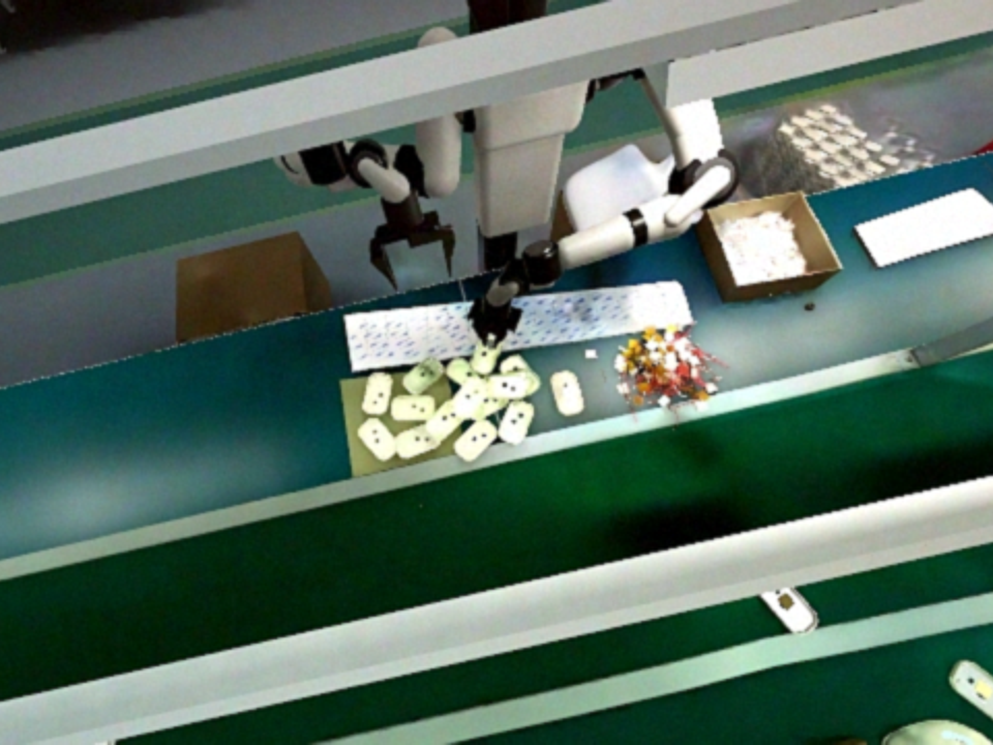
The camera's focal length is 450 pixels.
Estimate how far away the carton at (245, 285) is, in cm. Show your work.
Physical size ≈ 54.9 cm
Edges: (176, 302), (320, 268)
Apparent size = √((320 − 176)² + (302 − 268)²) = 148 px
Distance = focal length × physical size / apparent size = 450 × 54.9 / 148 = 166.9 cm
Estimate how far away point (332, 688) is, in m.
0.263
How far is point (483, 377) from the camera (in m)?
1.027
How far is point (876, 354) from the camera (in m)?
0.960
